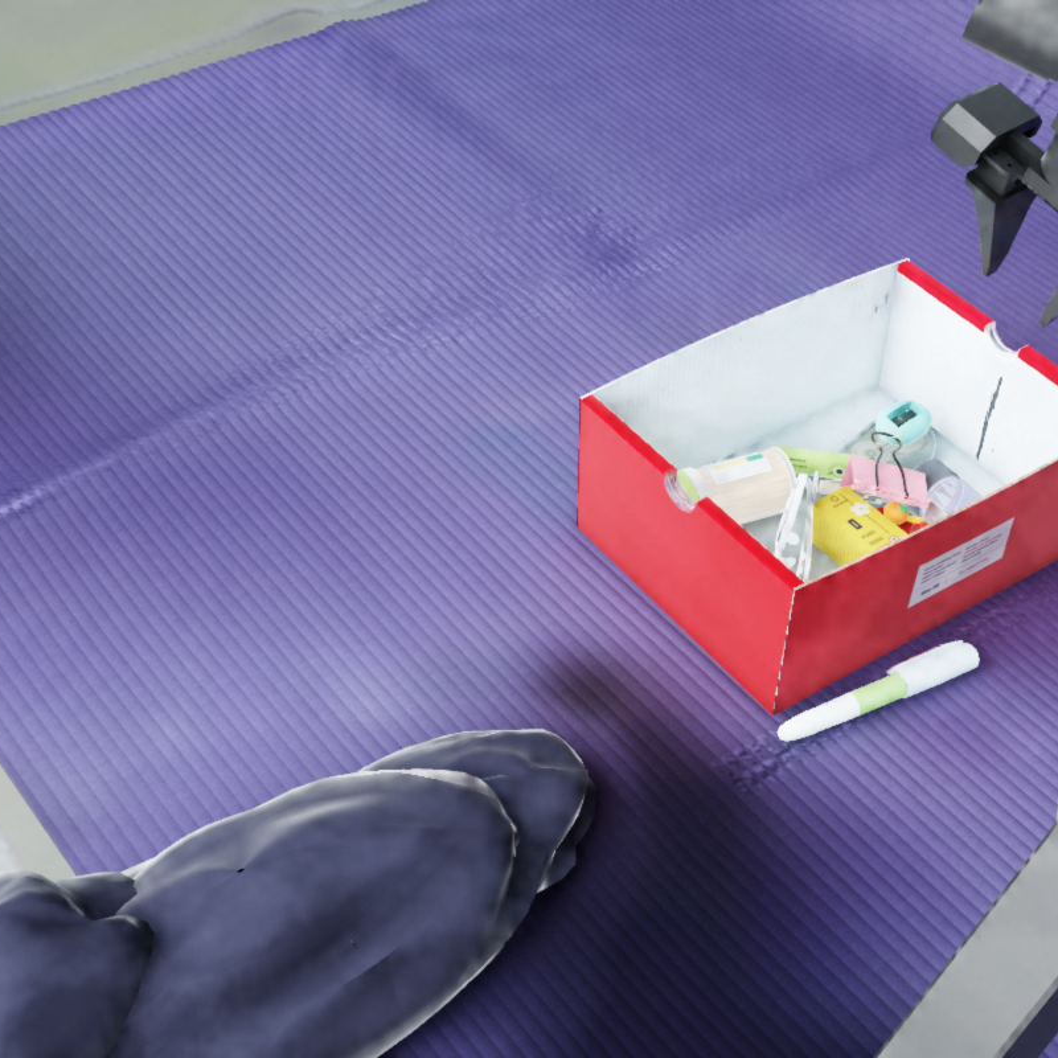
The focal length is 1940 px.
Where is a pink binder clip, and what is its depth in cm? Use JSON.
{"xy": [869, 484], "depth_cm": 120.3}
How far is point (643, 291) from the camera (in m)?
1.443
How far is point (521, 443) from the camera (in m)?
1.306
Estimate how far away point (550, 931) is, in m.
1.017
